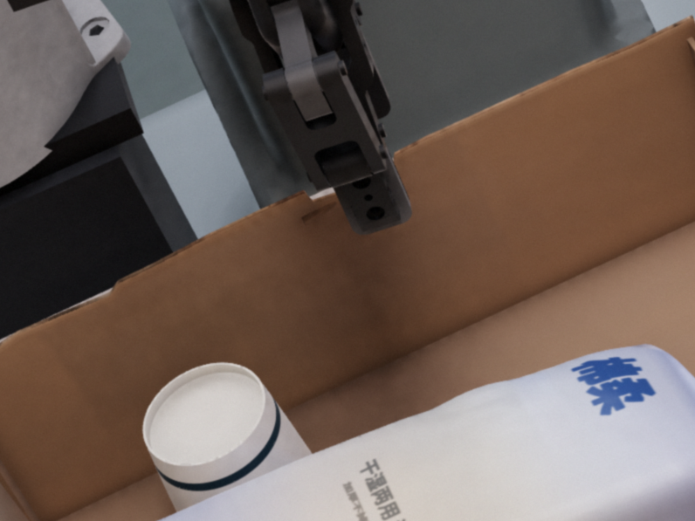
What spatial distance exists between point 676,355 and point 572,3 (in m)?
0.37

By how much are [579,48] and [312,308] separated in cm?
38.1

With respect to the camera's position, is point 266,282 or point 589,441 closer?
point 589,441

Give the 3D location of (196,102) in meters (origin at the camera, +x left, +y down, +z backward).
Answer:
(0.114, -0.119, -1.797)

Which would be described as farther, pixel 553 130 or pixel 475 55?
pixel 475 55

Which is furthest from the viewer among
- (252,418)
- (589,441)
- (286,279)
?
(286,279)

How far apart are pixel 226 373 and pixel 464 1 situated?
39.8 centimetres

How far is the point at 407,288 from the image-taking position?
40.44 inches

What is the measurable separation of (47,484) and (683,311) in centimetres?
28.5

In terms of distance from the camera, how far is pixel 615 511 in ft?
2.74

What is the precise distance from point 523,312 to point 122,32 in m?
0.32

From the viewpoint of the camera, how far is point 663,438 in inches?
33.40

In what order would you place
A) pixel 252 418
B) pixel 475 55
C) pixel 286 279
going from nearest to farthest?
pixel 252 418, pixel 286 279, pixel 475 55

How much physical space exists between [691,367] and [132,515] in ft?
0.82

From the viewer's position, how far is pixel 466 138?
3.225ft

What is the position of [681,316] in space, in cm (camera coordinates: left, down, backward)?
(-14.3, 2.4, -101.7)

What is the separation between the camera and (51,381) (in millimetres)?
1001

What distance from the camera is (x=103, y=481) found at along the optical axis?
3.433 feet

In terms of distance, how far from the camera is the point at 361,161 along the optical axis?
30.81 inches

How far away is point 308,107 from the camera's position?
752mm

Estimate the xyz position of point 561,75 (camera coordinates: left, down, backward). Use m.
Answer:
(-0.088, -0.076, -0.978)

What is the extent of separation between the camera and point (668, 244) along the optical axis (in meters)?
1.05

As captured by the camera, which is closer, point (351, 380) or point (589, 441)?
point (589, 441)
